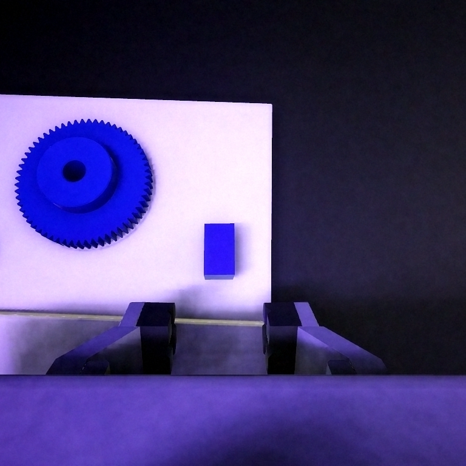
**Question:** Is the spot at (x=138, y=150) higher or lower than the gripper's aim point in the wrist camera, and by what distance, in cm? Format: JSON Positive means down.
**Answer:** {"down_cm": -5.0}

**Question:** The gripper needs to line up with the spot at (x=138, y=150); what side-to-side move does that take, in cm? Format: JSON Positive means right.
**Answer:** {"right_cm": -3.9}

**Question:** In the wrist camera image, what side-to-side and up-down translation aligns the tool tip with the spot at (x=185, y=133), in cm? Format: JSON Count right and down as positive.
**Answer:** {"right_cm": -1.7, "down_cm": -5.7}

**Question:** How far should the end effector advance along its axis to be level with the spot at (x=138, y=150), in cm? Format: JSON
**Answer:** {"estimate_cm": 6.8}

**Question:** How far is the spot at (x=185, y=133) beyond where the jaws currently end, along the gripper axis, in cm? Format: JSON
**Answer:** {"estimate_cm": 8.3}

